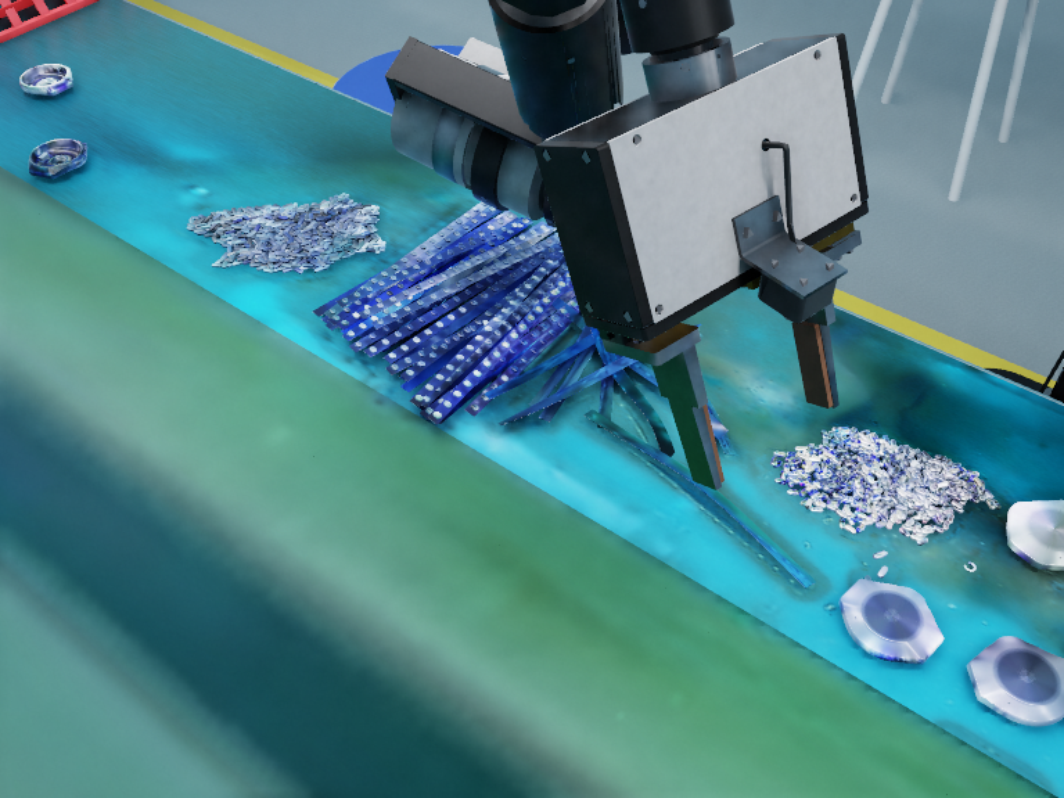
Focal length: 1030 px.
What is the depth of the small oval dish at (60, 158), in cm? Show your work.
Actual size: about 5.1 cm
Edge pixels: (29, 158), (85, 158)
Apparent size = 85 - 29 = 56 px
Depth = focal length * actual size / apparent size = 1030 * 5.1 / 56 = 93.8 cm
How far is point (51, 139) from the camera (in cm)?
95.9
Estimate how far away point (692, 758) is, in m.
0.54
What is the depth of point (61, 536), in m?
0.64
